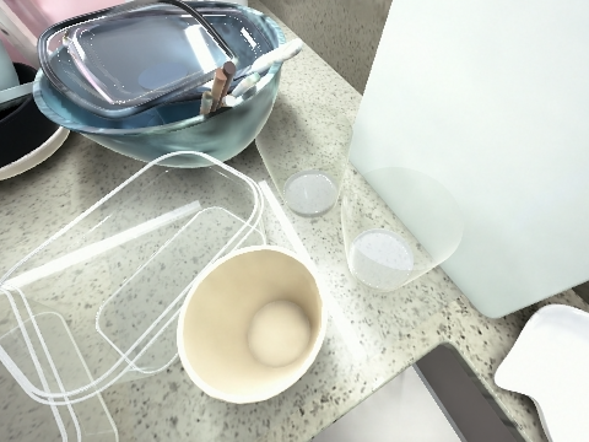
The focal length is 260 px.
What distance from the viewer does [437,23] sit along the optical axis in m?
0.18

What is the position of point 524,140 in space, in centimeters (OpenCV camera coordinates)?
(15.5, -5.4, 15.0)

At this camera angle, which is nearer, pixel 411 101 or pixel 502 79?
pixel 502 79

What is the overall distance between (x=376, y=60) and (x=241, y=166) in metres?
0.21

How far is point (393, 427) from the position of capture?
1.011 ft

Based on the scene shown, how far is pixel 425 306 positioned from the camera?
0.23m

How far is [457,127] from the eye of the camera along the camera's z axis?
18.9cm

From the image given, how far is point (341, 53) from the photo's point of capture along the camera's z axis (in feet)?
1.34

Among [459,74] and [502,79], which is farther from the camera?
[459,74]

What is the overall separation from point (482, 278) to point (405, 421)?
230mm

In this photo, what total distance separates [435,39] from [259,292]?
254mm

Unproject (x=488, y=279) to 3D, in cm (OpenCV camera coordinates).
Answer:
(17.3, 5.1, 20.2)

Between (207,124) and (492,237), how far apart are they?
26.8 centimetres

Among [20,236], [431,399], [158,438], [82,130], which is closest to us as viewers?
[158,438]

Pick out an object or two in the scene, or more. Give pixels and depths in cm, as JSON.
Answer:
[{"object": "glass", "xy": [411, 220], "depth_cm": 23.9}, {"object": "clear kitchenware", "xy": [146, 68], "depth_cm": 29.8}, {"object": "cream cup", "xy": [258, 313], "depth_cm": 25.0}, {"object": "white plate", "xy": [55, 144], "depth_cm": 37.9}, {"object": "white dish", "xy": [562, 355], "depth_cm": 19.2}, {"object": "clear container", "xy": [115, 323], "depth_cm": 27.0}]

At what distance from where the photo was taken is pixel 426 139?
8.59 inches

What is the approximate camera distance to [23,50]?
1.201 ft

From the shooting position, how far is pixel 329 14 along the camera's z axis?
0.39 meters
